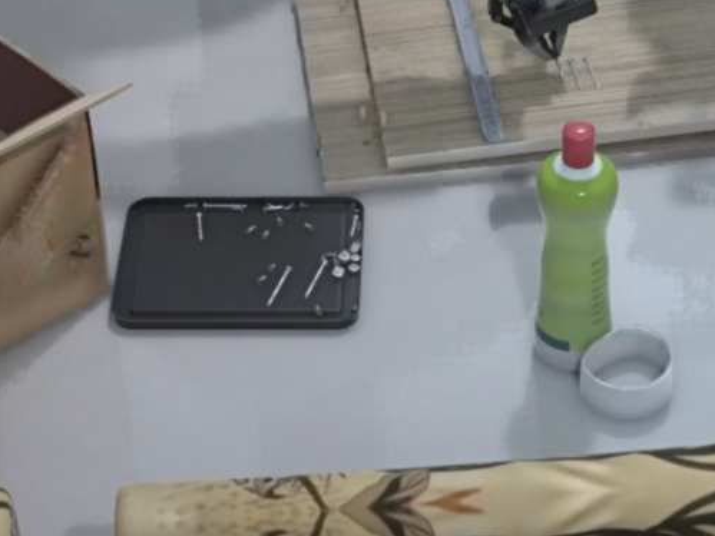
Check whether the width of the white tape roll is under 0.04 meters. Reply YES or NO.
NO
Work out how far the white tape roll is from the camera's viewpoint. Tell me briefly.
2.0 meters.
